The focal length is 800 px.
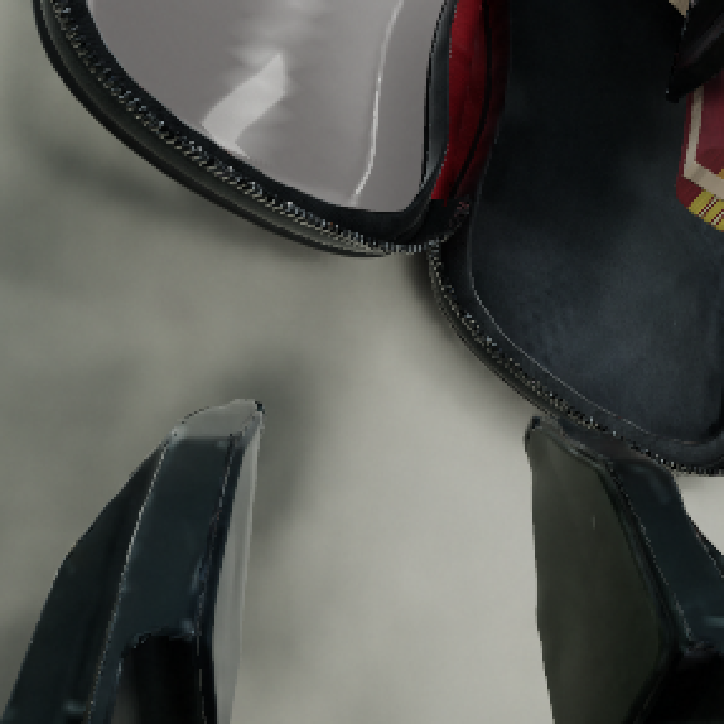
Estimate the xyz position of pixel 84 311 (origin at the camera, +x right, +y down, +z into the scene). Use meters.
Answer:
(-0.060, -0.011, 0.167)

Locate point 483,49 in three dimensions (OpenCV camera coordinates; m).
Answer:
(0.041, -0.102, 0.247)

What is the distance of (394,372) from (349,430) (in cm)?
1.9

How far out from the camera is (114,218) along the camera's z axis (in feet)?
0.590

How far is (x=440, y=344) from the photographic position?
0.194 m

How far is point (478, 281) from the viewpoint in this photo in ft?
0.669

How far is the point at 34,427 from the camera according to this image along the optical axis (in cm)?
15.2

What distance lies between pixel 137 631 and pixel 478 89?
8.44 inches

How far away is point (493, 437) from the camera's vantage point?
0.613 feet

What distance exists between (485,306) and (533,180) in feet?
0.170

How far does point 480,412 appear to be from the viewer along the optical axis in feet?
0.620

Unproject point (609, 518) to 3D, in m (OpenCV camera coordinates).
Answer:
(0.024, 0.015, 0.075)

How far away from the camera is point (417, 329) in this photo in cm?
19.4

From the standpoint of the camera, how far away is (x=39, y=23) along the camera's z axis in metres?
0.122

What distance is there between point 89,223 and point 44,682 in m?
0.140

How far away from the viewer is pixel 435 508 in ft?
0.571

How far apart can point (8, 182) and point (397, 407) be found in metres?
0.106
